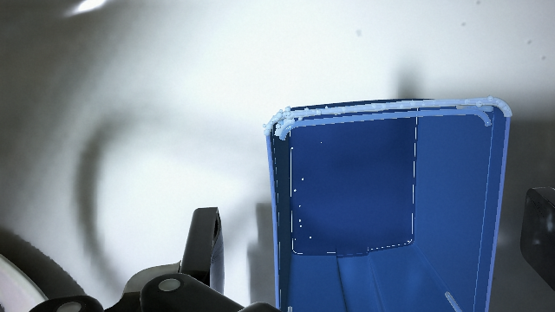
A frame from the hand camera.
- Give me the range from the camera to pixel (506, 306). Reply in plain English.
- The picture puts pixel (506, 306) at a depth of 20.8 centimeters.
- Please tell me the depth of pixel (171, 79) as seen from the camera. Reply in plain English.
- Pixel (171, 79) appears at a camera distance of 17.5 centimeters.
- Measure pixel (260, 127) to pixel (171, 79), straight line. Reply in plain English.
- Taking depth into account, pixel (260, 127) and pixel (171, 79) are 3.2 centimeters apart.
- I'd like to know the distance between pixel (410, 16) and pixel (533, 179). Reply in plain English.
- A string stretched from pixel (410, 16) to pixel (533, 179) would measure 7.3 centimeters.
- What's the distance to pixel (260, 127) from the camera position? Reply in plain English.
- The depth of pixel (260, 127) is 18.1 centimeters.
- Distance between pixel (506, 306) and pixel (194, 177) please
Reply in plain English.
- Taking depth into account, pixel (506, 306) and pixel (194, 177) are 12.6 centimeters apart.
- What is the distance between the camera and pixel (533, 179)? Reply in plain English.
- In this image, the depth of pixel (533, 179) is roughly 19.1 centimeters.
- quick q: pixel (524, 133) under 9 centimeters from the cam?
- No.
